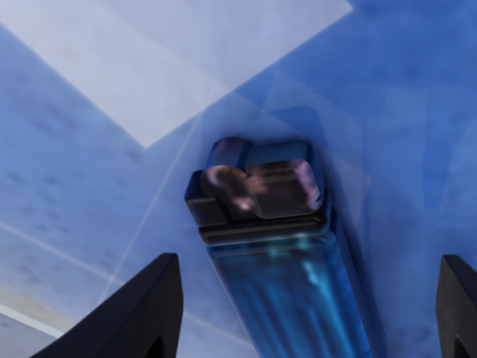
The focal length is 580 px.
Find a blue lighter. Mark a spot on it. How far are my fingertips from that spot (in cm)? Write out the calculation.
Where the fingertips would meet: at (309, 277), depth ≈ 11.3 cm
Blue lighter: at (254, 244), depth ≈ 11.5 cm
Ahead = object depth - fingertip depth = 11.5 - 11.3 = 0.2 cm
Right of the fingertips ≈ -1.1 cm
Down from the fingertips ≈ -0.6 cm
Straight-line distance = √(ahead² + right² + down²) = √(0.2² + (-1.1)² + (-0.6)²) = 1.3 cm
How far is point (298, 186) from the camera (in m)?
0.105
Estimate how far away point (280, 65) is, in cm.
10.3
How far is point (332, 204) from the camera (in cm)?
12.1
